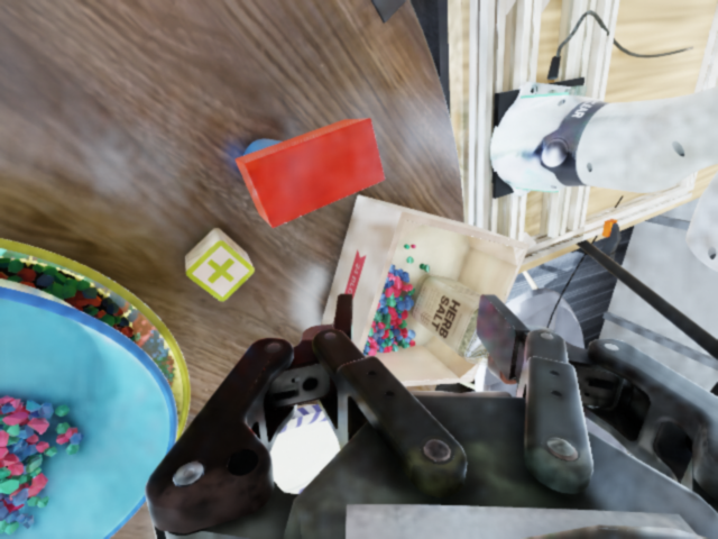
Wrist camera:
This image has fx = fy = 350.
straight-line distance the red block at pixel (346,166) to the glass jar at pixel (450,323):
16.5 cm.
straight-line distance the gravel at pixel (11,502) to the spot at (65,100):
20.9 cm.
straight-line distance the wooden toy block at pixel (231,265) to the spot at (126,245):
6.4 cm.
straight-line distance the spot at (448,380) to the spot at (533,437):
23.3 cm.
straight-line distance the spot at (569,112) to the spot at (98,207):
55.7 cm.
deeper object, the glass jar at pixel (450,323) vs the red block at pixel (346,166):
The glass jar.
